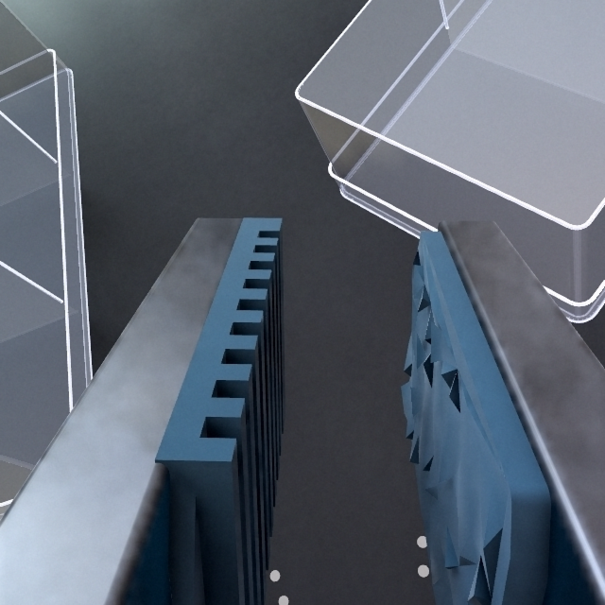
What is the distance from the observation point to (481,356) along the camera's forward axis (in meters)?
0.048

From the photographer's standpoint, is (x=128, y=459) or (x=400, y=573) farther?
(x=400, y=573)

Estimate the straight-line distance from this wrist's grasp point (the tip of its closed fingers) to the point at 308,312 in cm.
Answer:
16.5

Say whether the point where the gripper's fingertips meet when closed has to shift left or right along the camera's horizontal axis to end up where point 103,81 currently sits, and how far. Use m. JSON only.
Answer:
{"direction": "left", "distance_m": 0.098}

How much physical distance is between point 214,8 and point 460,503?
1.048 ft

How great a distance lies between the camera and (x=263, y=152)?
0.914ft

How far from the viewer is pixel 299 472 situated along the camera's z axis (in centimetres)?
22.1

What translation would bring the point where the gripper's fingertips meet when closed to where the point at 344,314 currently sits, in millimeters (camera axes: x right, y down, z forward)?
(10, 2, 160)

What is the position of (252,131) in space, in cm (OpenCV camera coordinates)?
(-2.0, -6.9, 28.5)

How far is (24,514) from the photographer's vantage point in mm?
33

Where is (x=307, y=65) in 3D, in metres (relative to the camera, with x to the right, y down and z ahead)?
(0.002, -0.097, 0.289)

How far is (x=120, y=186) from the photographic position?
0.298 meters

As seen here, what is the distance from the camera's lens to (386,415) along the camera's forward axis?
21.8 centimetres

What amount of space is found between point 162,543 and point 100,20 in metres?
0.362

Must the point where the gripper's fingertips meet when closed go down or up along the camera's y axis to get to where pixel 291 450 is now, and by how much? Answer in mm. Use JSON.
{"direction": "down", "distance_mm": 45}

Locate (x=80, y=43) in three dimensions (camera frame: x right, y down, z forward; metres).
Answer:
(-0.109, -0.128, 0.348)

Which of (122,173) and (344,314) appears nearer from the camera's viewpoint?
(344,314)

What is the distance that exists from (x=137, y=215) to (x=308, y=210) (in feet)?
0.248

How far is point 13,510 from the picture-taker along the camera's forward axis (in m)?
0.033

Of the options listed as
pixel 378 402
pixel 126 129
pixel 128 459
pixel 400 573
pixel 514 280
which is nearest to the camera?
pixel 128 459

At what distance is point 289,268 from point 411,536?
3.95 inches

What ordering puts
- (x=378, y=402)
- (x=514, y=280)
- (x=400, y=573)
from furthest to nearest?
1. (x=378, y=402)
2. (x=400, y=573)
3. (x=514, y=280)

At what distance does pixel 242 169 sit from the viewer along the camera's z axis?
0.914 feet

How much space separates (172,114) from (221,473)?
0.944 ft

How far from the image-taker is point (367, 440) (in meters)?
0.217

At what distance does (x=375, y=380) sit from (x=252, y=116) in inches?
5.01

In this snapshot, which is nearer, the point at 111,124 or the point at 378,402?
the point at 378,402
